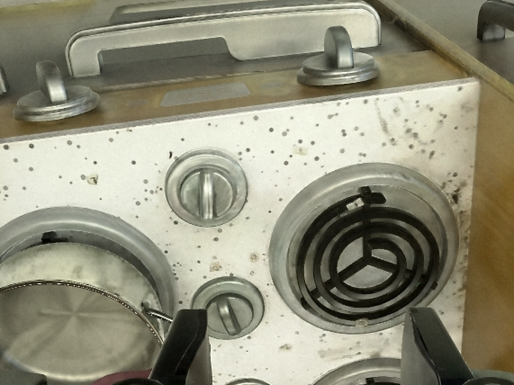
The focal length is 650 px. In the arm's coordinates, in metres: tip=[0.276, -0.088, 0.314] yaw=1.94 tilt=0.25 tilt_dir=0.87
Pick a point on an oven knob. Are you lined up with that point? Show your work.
Oven knob: at (51, 84)
Spot straight below the gripper: (230, 15)
Error right in the picture ≈ -0.118 m
Error up in the picture ≈ -0.021 m
Picture right, in the arm's axes = (cos(yaw), sin(yaw)) = (cos(1.94), sin(1.94)) = (-0.361, 0.933)
Picture up, in the arm's axes = (-sin(yaw), cos(yaw)) = (-0.933, -0.361)
Move = error right × picture right + error up × picture up = -0.118 × (-0.361, 0.933) + (-0.021) × (-0.933, -0.361) = (0.062, -0.103) m
New position = tip + move = (0.276, -0.088) + (0.062, -0.103) = (0.338, -0.191) m
Length of the move = √(0.062² + (-0.103)²) = 0.120 m
Lined up (within 0.02 m)? 0.120 ≥ 0.02, so no
